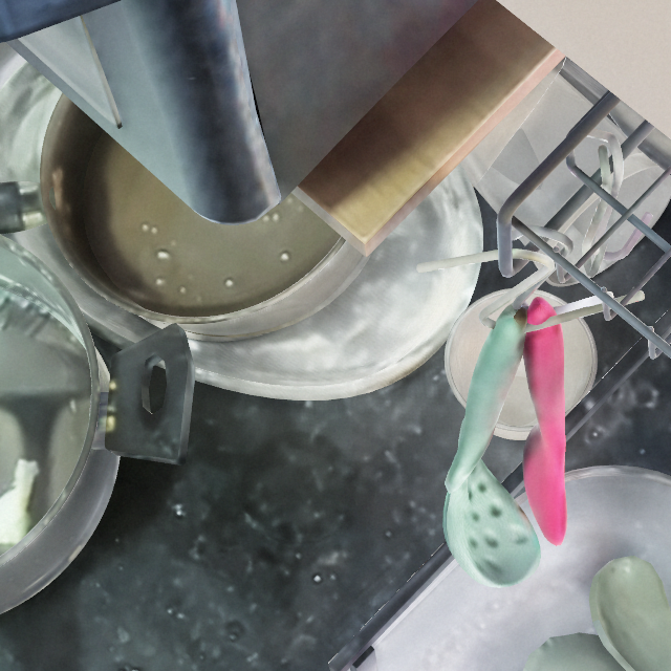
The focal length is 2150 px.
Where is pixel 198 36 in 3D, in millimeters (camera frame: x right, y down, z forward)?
(-41, -90, 645)

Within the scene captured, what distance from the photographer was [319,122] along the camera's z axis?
0.757 meters

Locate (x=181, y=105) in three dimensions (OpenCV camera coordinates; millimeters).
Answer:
(-49, -74, 689)

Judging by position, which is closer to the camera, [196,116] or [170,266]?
[196,116]

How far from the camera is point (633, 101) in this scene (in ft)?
1.630

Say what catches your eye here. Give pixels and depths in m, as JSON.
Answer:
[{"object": "green slotted spoon", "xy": [472, 521], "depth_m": 0.972}]

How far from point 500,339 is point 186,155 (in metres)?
0.133

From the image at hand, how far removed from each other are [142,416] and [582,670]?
0.318 metres

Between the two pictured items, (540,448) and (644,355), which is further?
(644,355)

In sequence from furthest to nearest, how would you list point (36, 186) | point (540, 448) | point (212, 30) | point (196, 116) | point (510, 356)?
point (36, 186)
point (540, 448)
point (510, 356)
point (196, 116)
point (212, 30)

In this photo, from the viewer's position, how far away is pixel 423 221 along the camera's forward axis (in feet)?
3.908

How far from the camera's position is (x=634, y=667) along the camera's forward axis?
3.960ft

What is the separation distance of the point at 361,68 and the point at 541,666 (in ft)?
1.841

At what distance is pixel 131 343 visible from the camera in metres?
1.134

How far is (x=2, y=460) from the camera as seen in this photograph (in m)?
1.147

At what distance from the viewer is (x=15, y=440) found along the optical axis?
3.776 ft

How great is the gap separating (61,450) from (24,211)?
0.129 meters

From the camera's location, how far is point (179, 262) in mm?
1166
